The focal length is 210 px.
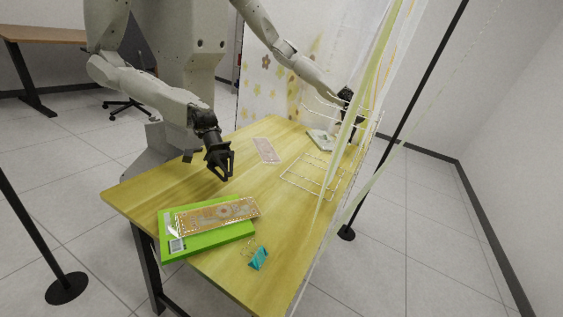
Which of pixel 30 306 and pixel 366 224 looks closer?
pixel 30 306

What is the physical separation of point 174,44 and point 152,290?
97.6cm

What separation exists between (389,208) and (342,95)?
4.656 ft

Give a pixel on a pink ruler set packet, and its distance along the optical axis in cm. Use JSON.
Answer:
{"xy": [271, 158], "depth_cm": 92.4}

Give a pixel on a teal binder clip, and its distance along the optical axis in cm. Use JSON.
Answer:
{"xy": [257, 264], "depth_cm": 50.6}

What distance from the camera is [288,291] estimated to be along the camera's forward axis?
47.8cm

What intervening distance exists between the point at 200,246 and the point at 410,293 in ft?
4.675

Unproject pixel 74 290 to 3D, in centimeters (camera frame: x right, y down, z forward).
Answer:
(-97.5, 61.9, 100.9)

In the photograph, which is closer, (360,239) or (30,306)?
(30,306)

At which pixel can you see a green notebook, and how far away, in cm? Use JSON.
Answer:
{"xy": [221, 238], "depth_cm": 53.9}

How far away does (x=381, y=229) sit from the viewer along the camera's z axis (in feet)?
5.732

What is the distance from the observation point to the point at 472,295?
1.395 meters

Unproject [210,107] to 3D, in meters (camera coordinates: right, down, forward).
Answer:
(-0.351, -0.250, 1.062)

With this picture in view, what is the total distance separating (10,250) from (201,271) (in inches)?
54.84

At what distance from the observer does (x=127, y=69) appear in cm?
74.3

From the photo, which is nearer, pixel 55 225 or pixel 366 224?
pixel 55 225

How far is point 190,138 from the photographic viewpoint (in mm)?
1022

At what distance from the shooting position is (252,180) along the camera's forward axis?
0.785 metres

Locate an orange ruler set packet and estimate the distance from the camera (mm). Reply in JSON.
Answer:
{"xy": [210, 220], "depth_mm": 569}

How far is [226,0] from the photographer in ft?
2.692

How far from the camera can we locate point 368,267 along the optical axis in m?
1.425
